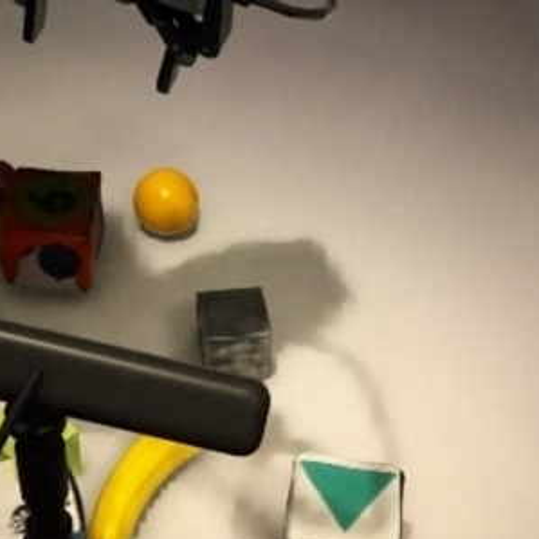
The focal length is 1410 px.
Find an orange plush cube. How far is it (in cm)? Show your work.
Pixel: (53, 238)
Endpoints: (45, 290), (52, 169)
Size in pixels = √((52 - 45)² + (290 - 169)²) = 121 px
Physical size ≈ 10.4 cm
Distance = focal length × physical size / size in pixels = 1410 × 10.4 / 121 = 121.2 cm
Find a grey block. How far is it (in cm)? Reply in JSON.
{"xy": [244, 348], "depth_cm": 113.1}
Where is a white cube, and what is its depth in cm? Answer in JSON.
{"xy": [350, 534], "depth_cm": 95.8}
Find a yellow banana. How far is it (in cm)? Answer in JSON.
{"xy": [112, 536], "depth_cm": 101.0}
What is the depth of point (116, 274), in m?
1.237
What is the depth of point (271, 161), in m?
1.351
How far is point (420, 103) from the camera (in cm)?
142.1
